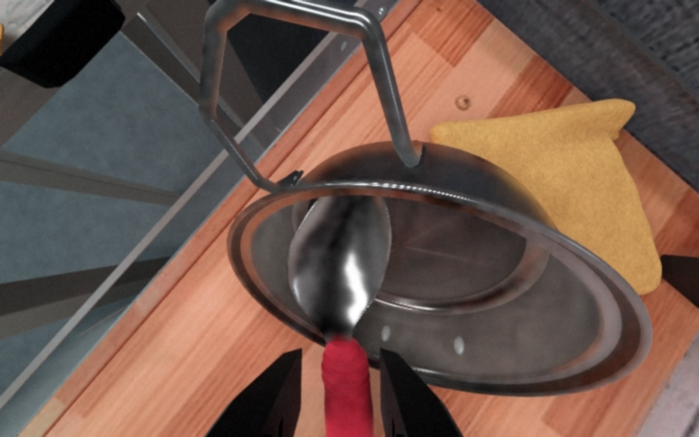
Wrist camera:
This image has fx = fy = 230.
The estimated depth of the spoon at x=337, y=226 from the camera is 8 centimeters.
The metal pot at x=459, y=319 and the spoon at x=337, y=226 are 7 centimeters apart.
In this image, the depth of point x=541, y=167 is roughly 12 centimeters.
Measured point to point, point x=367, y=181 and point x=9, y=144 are 142 centimeters apart.
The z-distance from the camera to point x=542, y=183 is 12 centimeters.
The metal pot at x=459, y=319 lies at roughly 10 centimeters from the camera.
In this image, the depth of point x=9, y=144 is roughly 78 centimeters.
